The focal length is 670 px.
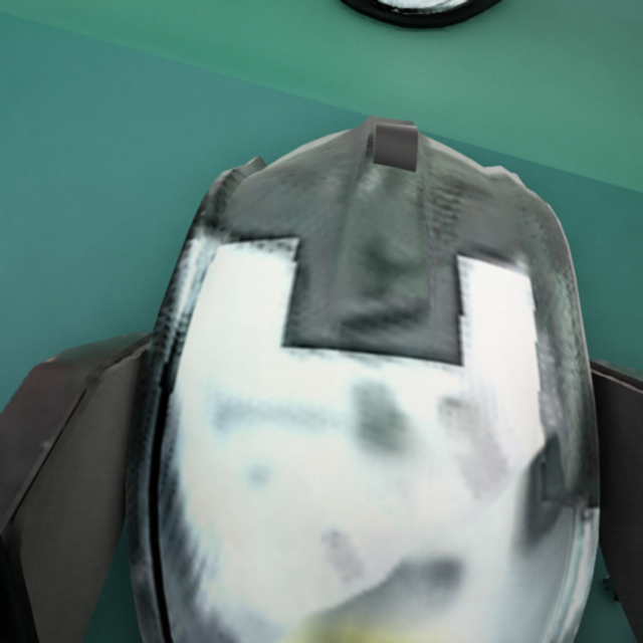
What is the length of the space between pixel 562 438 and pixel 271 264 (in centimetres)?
4.7

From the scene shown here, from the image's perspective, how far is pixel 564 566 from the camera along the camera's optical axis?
94 mm

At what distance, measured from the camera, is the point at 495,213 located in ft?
0.368

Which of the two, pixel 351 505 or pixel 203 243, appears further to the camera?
pixel 203 243

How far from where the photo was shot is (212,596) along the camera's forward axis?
0.286 feet

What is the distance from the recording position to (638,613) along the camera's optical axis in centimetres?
8.3

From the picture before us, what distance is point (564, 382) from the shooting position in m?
0.095

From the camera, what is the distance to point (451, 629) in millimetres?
84

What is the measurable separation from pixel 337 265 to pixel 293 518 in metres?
0.035

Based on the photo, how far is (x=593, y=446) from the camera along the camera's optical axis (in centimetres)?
9.5

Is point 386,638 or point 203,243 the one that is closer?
point 386,638

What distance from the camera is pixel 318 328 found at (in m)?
0.092

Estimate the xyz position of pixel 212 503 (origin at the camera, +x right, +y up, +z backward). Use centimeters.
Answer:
(-1.4, -2.4, -8.7)

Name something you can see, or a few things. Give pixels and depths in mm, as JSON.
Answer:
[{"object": "opened computer mouse", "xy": [308, 387], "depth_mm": 88}]

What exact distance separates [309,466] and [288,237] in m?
0.035

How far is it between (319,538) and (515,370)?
0.115ft

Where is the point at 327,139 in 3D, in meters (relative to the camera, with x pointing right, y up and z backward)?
(0.001, 0.035, -0.129)
